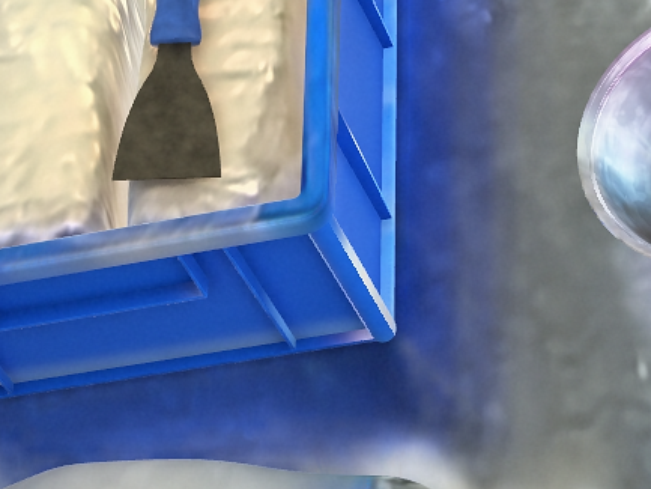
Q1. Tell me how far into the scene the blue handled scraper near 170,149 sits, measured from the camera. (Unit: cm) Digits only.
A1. 204

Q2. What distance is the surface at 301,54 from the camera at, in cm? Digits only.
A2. 206

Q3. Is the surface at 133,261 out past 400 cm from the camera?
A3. Nope

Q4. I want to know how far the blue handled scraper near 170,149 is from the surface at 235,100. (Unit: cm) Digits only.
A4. 5

